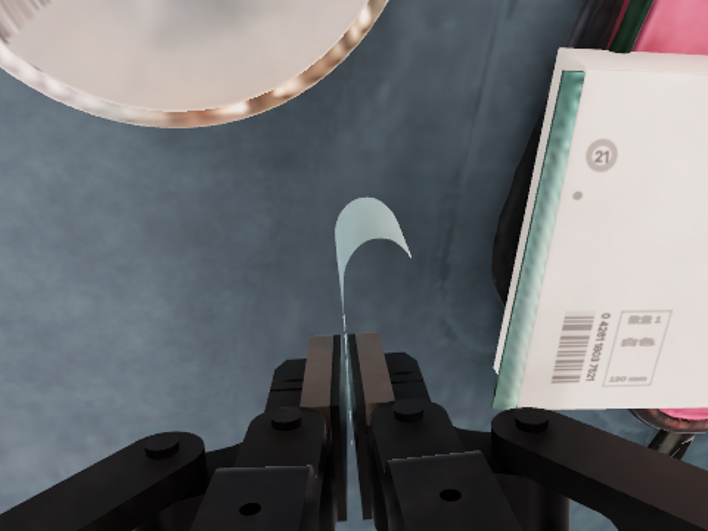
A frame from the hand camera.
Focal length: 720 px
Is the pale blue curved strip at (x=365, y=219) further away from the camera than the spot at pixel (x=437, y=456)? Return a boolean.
true

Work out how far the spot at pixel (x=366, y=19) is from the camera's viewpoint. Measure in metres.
0.116 m

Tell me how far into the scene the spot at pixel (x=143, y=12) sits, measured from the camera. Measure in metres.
0.159 m

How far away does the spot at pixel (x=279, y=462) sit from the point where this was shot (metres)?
0.102 m

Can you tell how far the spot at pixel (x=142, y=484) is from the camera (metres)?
0.098 m

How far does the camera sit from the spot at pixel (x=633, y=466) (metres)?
0.095 m

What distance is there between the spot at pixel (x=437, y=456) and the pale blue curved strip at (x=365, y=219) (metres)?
0.060 m

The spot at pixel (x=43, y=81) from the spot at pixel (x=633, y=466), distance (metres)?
0.103 m

